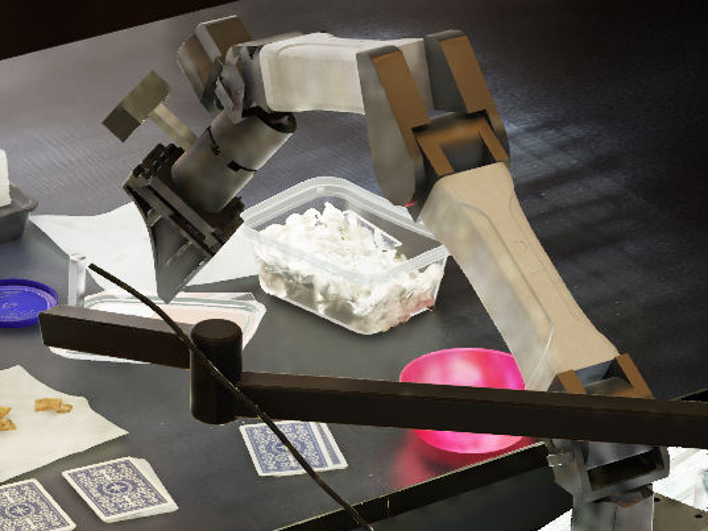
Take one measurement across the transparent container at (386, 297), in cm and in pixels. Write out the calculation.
Actual size ≈ 18.9 cm
Edge pixels: (246, 209), (436, 294)
Apparent size = √((436 - 246)² + (294 - 209)²) = 208 px
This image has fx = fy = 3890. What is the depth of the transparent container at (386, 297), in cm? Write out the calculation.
Depth = focal length × actual size / apparent size = 3890 × 18.9 / 208 = 353.5 cm
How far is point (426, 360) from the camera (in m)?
3.29
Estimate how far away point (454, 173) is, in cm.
304.5
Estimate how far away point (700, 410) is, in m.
2.46
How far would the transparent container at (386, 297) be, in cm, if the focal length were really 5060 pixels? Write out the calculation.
Depth = focal length × actual size / apparent size = 5060 × 18.9 / 208 = 459.8 cm
